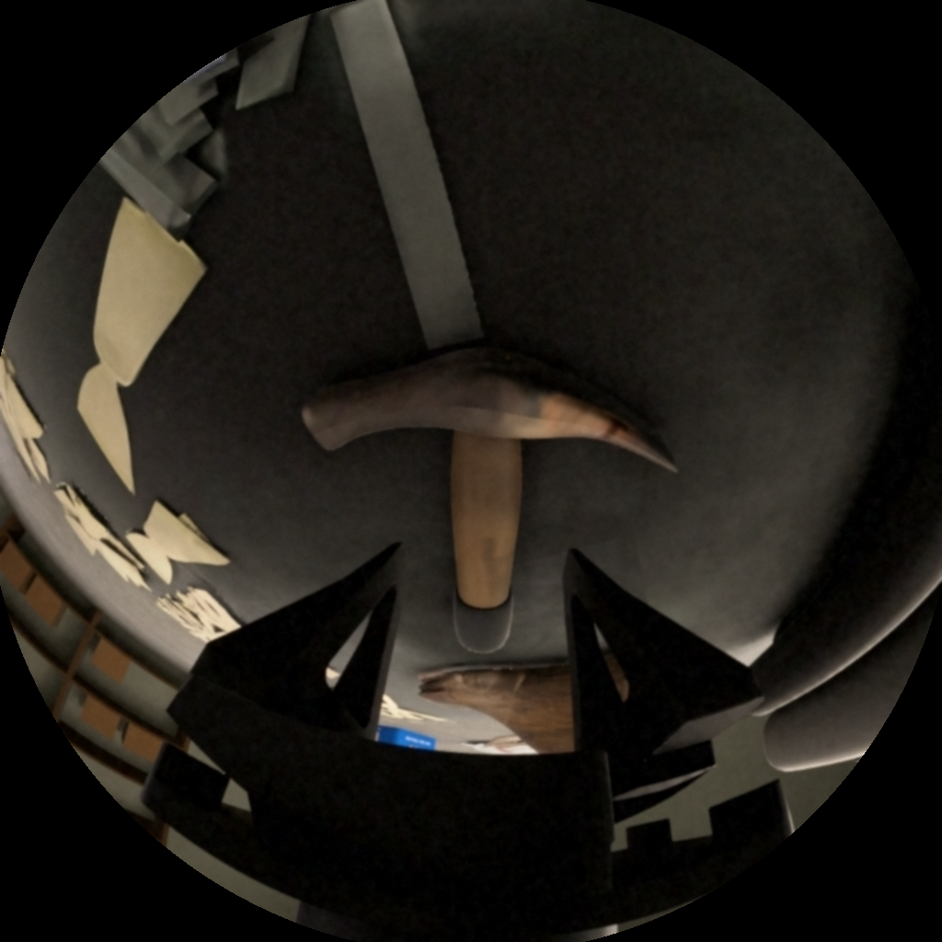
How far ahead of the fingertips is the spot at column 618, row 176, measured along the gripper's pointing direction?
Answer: 14mm.
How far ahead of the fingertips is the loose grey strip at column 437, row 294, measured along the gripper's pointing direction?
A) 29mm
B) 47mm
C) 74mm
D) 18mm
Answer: D
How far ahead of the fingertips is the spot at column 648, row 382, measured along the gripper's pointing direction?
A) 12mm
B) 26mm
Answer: B
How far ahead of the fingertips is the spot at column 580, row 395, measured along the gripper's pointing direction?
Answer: 6mm.
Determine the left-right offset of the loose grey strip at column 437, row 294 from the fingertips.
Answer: Left 17mm.
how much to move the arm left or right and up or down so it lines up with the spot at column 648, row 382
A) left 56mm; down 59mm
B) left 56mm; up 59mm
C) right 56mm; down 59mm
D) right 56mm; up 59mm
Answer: D
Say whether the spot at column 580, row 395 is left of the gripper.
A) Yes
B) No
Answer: B
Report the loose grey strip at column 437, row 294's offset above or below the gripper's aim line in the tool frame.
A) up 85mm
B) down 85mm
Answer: A
